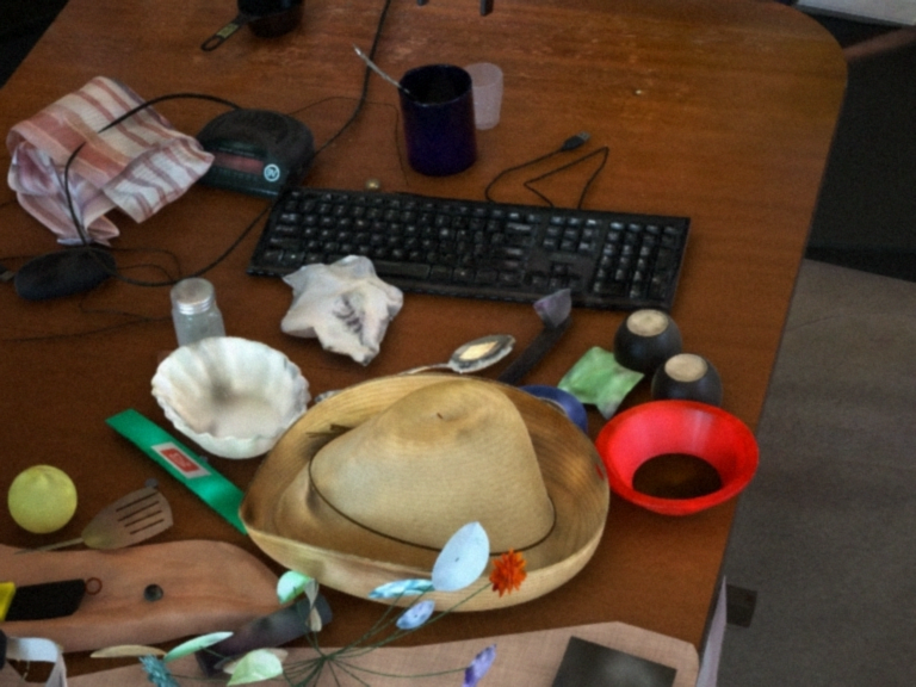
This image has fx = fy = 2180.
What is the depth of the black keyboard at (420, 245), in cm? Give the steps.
True size ≈ 45.2 cm
Edge pixels: (261, 233), (681, 267)
Apparent size = sqrt((681 - 261)^2 + (267 - 233)^2) = 421 px
Distance from the camera = focal length * true size / apparent size = 2180 * 45.2 / 421 = 234.1 cm
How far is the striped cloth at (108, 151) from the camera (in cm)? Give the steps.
True size ≈ 18.4 cm
Edge pixels: (28, 211), (160, 114)
Apparent size = sqrt((160 - 28)^2 + (211 - 114)^2) = 164 px
Distance from the camera = focal length * true size / apparent size = 2180 * 18.4 / 164 = 244.6 cm
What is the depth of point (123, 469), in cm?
208.9
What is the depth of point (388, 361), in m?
2.18
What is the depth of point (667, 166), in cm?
239.5
